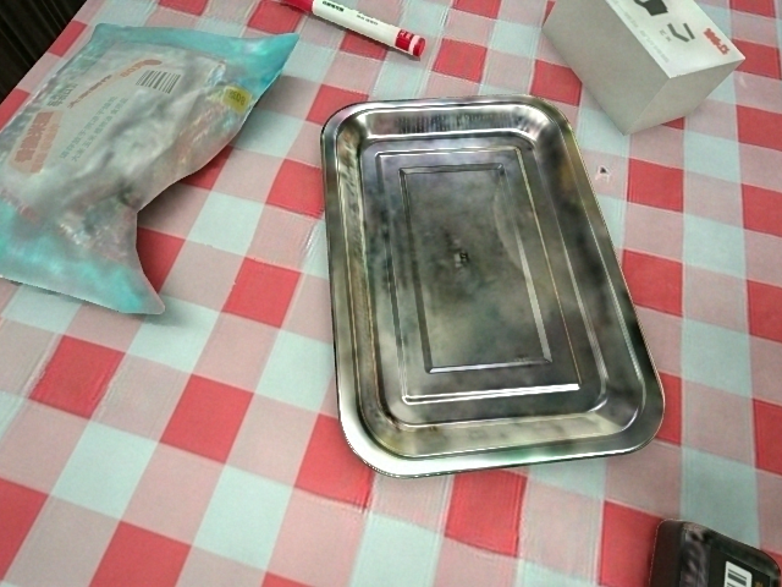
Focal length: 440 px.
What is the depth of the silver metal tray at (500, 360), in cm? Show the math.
True size: about 18.3 cm
Edges: (330, 296), (620, 264)
Size in the image = sqrt((620 - 330)^2 + (296 - 264)^2) = 292 px
Depth = focal length * true size / size in the image = 440 * 18.3 / 292 = 27.6 cm
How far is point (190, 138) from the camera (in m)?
0.290
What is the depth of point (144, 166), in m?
0.269
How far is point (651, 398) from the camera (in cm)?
24.6
